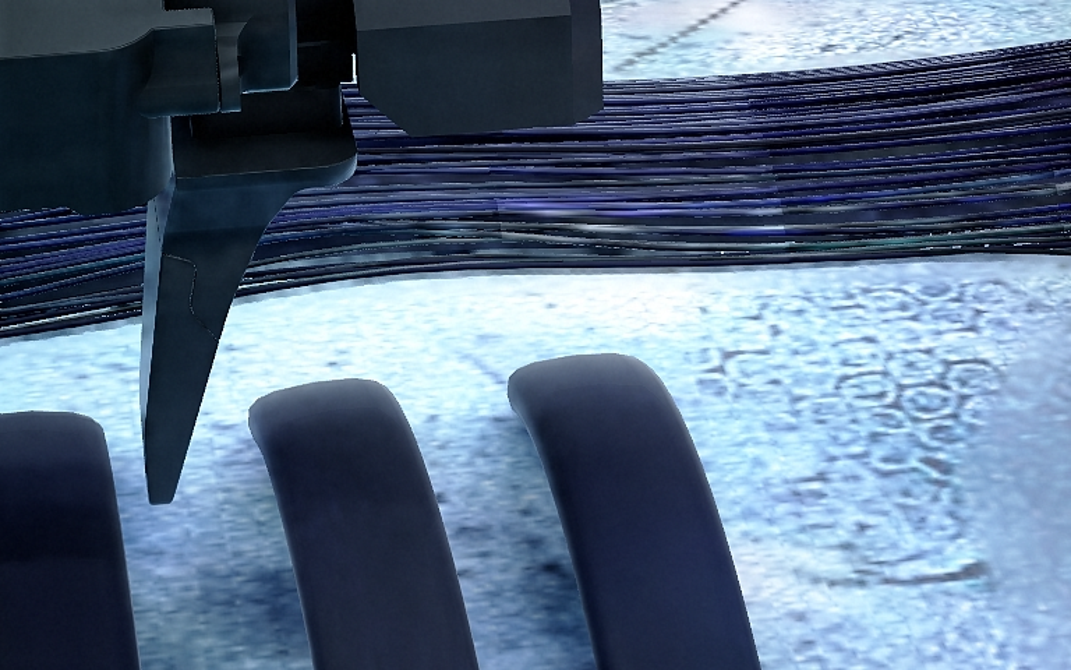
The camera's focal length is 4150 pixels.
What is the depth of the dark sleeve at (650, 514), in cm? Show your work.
Real span ≈ 2.6 cm
Edges: (566, 542), (712, 494)
Span in the image = √((712 - 566)² + (542 - 494)²) = 154 px
Depth = focal length × real span / span in the image = 4150 × 2.6 / 154 = 70.1 cm
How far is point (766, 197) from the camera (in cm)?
79.4
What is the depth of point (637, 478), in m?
0.675
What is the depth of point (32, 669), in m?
0.644
